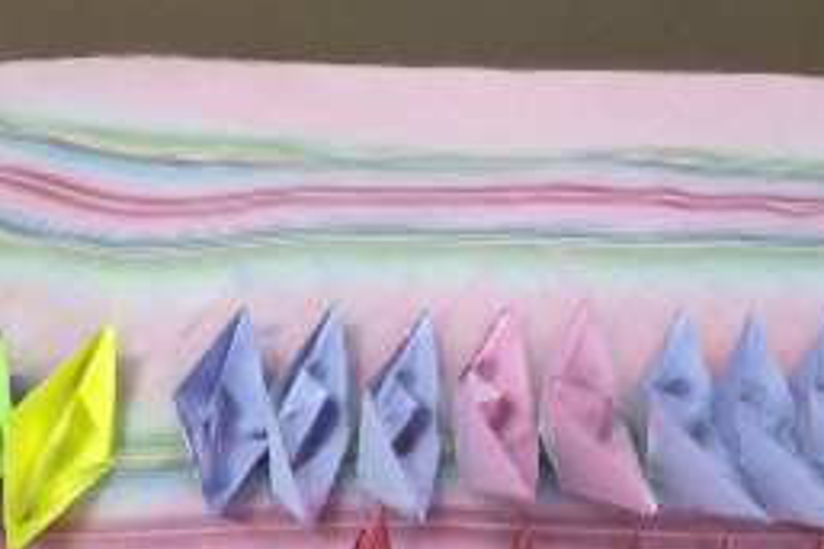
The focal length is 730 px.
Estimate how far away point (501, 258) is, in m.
0.31
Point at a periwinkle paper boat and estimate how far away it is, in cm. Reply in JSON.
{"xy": [674, 377], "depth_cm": 26.1}
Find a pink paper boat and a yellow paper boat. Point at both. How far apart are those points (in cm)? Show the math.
Pink paper boat: pixel (585, 409), depth ~ 24.4 cm
Yellow paper boat: pixel (78, 431), depth ~ 26.2 cm
Offset in the image plane ~ 17.6 cm
Depth offset = 26.2 - 24.4 = 1.8 cm
Straight-line distance = sqrt(offset in the image plane**2 + depth offset**2) = sqrt(17.6**2 + 1.8**2) = 17.7 cm
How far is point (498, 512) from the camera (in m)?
0.24
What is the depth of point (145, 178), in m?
0.34
